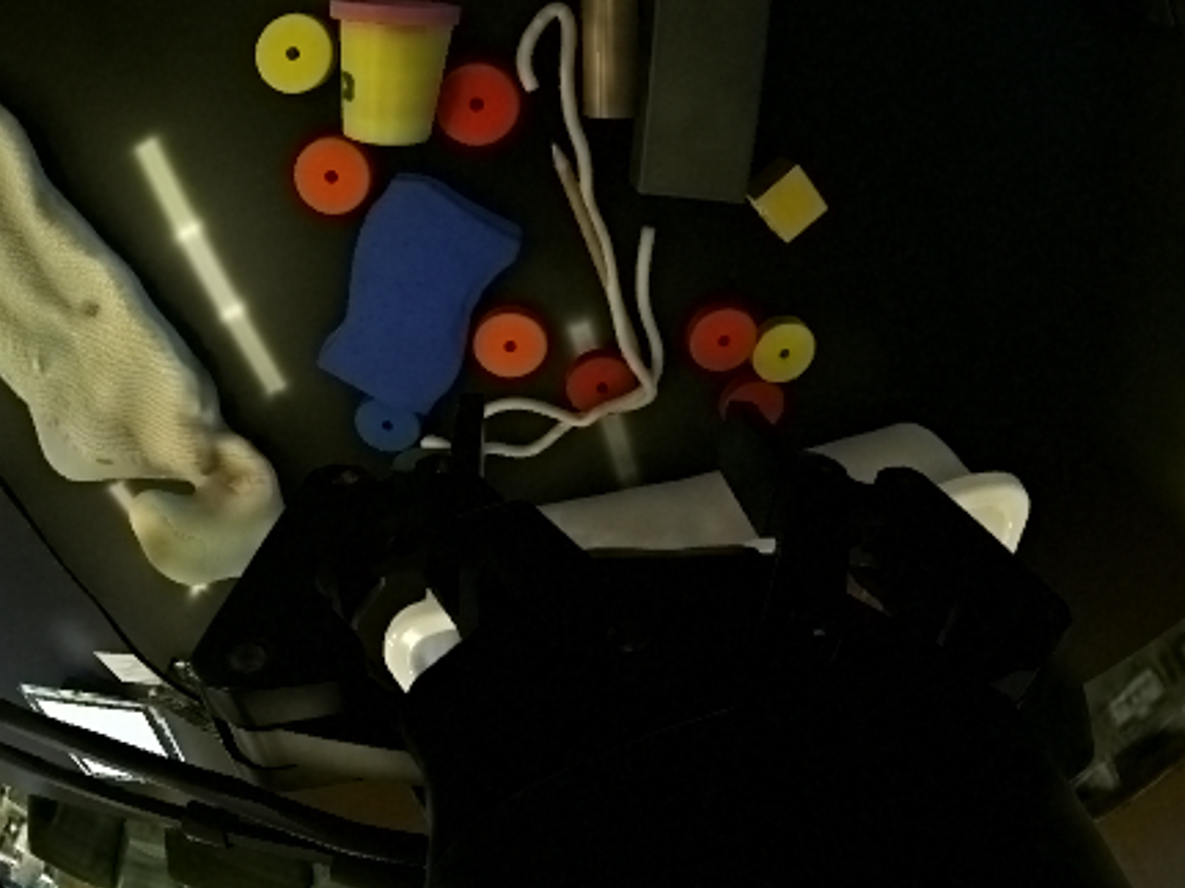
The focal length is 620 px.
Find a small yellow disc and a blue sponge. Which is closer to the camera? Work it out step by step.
Small yellow disc: pixel (303, 78), depth ≈ 24.2 cm
Blue sponge: pixel (400, 358), depth ≈ 29.9 cm
Comparison: 24.2 < 29.9
Closer to the camera: small yellow disc
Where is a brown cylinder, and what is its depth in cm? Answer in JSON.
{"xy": [603, 15], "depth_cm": 21.6}
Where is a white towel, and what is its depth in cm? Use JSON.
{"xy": [20, 276], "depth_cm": 26.4}
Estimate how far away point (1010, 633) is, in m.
0.069
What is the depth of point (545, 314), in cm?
31.0
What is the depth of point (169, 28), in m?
0.236
